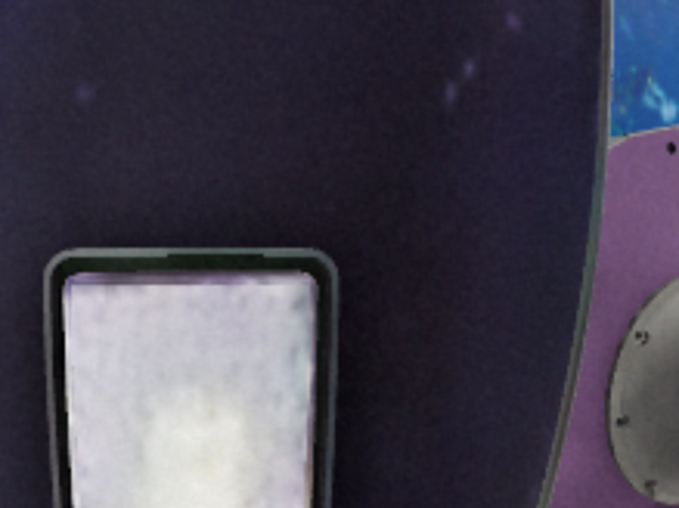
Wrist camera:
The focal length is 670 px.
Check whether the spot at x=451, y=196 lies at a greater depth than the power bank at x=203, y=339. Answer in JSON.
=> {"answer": true}
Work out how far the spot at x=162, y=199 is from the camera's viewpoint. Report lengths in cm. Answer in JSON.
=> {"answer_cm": 15.0}
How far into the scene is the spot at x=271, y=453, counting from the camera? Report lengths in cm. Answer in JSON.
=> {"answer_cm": 14.2}
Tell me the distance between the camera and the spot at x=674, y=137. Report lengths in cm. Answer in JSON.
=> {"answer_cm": 64.9}
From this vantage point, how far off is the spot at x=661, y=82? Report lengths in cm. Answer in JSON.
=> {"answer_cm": 98.9}
